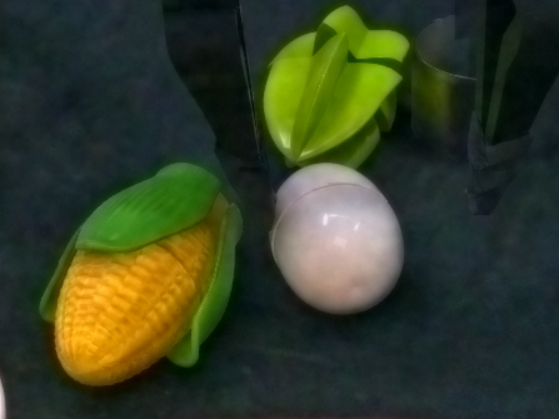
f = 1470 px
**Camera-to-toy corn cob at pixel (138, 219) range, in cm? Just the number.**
41.8

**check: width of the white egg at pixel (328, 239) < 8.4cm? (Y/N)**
Y

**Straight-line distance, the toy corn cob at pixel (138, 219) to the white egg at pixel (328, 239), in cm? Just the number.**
5.5

